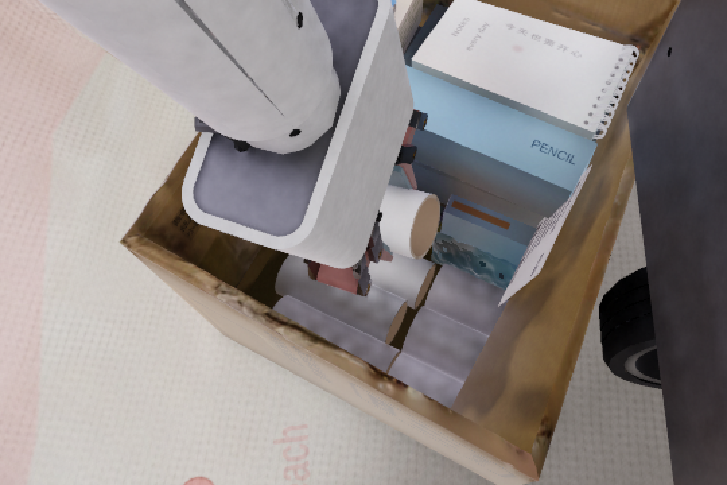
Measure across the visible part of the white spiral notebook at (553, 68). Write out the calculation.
Real size ≈ 13.9 cm
Edge pixels: (439, 22), (621, 96)
Size in the image = √((621 - 439)² + (96 - 22)²) = 196 px
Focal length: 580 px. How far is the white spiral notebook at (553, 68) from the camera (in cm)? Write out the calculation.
Distance = focal length · real size / size in the image = 580 · 13.9 / 196 = 41.1 cm
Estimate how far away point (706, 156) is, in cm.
22.1
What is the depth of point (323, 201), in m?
0.167
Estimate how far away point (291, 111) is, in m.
0.139
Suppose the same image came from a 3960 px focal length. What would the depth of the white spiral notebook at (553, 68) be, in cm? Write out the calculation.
Distance = focal length · real size / size in the image = 3960 · 13.9 / 196 = 280.8 cm
